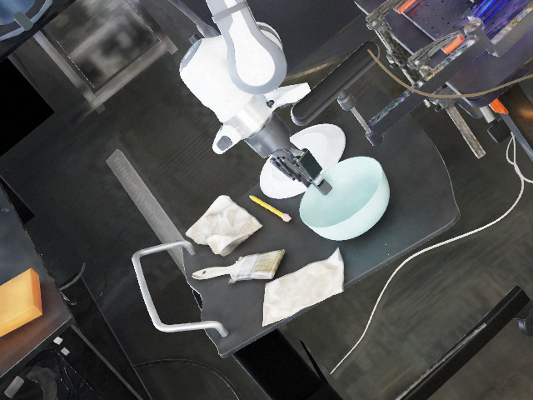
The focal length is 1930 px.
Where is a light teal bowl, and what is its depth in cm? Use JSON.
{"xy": [348, 216], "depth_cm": 350.5}
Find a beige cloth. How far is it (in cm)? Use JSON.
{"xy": [325, 276], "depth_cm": 341.8}
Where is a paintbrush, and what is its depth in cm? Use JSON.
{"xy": [237, 272], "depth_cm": 356.4}
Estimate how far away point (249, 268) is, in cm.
354.7
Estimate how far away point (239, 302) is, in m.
3.517
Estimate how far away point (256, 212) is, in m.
3.688
